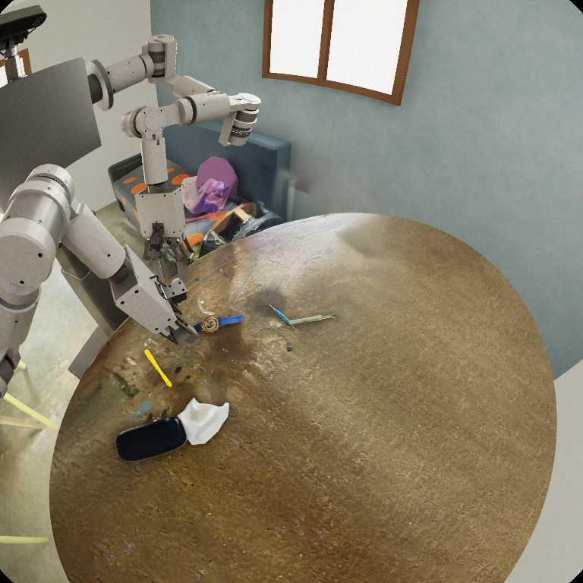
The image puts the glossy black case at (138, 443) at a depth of 37 centimetres.
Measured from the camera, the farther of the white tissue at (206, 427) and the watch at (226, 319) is the watch.
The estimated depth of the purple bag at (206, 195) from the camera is 174 centimetres.
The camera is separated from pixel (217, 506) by 34 centimetres.
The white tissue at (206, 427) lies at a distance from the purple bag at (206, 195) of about 164 centimetres.
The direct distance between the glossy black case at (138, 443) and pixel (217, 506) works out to 17 centimetres.
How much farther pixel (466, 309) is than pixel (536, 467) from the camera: 29 centimetres.
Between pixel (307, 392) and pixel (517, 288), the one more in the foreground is pixel (307, 392).
